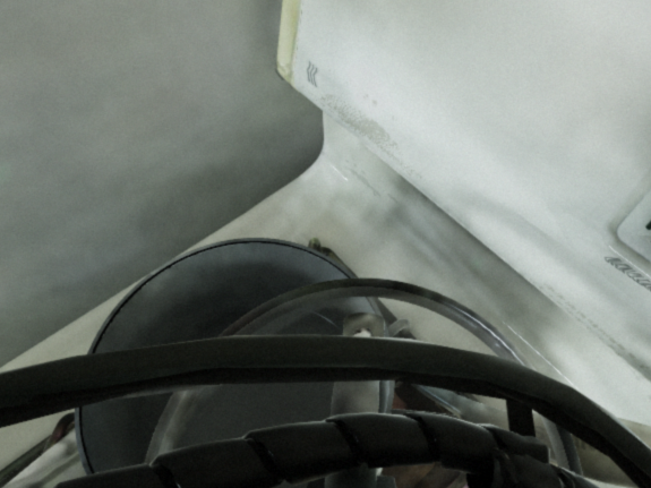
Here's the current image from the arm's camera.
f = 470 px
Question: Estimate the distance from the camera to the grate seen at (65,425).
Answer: 0.332 m

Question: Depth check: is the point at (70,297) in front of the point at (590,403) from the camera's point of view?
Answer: no

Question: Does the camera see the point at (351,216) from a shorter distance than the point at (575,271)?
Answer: no

